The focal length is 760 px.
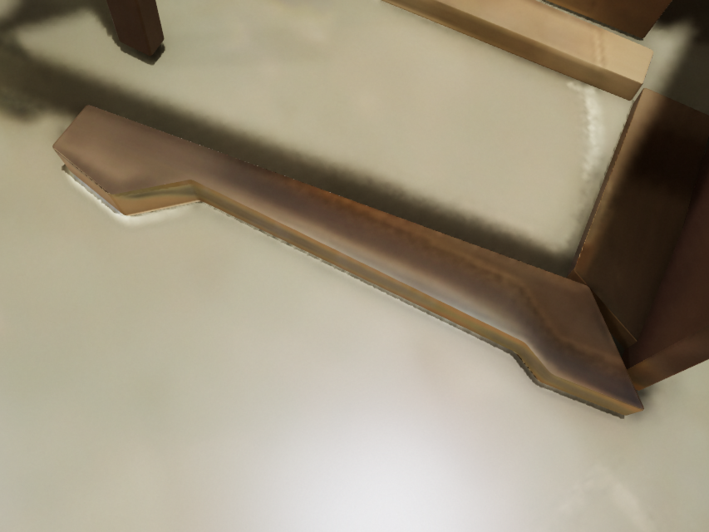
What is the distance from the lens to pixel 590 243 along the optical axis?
0.541 meters

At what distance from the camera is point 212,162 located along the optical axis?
0.536m

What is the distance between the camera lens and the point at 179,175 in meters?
0.533

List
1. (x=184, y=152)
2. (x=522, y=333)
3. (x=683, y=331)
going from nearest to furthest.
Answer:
(x=683, y=331)
(x=522, y=333)
(x=184, y=152)

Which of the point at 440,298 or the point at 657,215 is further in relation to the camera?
the point at 657,215

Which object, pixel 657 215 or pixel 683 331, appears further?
pixel 657 215

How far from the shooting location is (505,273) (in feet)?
1.686

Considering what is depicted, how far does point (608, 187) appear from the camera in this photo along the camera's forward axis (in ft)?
1.828

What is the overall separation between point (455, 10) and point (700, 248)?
0.894ft

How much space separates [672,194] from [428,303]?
0.664ft

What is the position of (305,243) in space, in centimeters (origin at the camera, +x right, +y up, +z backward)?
(-3.4, 1.6, -53.7)

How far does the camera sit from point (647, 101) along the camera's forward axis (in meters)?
0.584

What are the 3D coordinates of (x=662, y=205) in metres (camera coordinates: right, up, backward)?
(0.227, 0.044, -0.553)

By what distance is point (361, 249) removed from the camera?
0.518m

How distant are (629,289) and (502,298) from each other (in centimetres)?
9.7

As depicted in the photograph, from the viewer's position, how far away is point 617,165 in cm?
56.4

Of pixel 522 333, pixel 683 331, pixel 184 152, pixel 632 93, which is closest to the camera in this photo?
pixel 683 331

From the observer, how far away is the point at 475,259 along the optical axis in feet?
1.695

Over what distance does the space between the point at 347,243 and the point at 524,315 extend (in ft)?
0.421

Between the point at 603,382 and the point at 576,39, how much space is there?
0.918 ft

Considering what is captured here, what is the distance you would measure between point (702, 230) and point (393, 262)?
20.4cm

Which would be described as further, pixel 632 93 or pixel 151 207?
pixel 632 93

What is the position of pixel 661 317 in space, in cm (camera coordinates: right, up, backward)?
(19.8, -3.4, -48.6)
